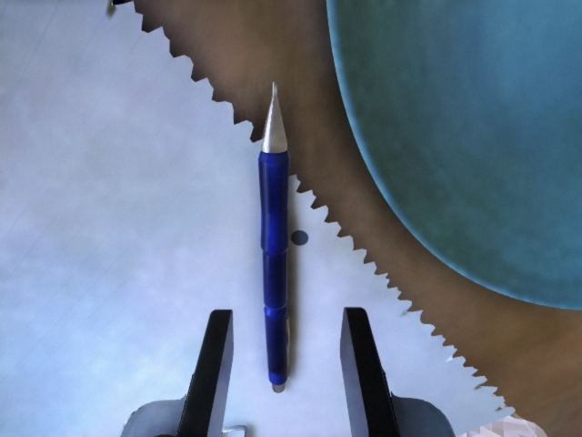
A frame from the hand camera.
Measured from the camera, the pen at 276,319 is 5.3 inches away.
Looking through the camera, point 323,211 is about 4.5 inches away.
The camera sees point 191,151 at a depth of 4.1 inches.
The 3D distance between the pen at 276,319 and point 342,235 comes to 1.9 inches.
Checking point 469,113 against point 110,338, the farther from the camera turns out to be point 110,338.
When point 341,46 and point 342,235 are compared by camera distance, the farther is point 342,235.
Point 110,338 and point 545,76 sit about 8.3 inches from each other.
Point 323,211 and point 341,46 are 2.1 inches apart.
